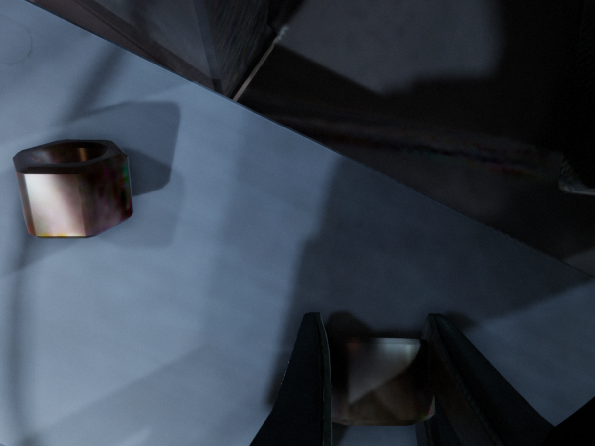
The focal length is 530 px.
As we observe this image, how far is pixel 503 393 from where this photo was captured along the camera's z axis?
0.08 meters

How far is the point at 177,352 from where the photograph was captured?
0.12 metres

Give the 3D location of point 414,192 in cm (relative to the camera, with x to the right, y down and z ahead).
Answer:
(2.8, -0.7, 12.8)

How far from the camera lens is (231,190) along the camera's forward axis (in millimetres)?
125

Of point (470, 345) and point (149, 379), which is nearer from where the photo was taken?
point (470, 345)

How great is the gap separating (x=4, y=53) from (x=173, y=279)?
0.07m

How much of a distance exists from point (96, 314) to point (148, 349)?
0.01 meters

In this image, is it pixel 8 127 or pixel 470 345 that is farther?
pixel 8 127

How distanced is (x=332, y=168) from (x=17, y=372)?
86 mm

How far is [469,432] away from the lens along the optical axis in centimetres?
8.2

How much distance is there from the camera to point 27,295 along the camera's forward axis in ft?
0.40

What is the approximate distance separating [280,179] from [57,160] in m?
0.05

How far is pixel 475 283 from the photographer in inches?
5.06

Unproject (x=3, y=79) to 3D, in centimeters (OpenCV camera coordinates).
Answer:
(-6.7, -3.3, 12.1)

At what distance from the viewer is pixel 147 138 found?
0.12m

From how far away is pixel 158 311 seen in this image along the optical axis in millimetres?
122
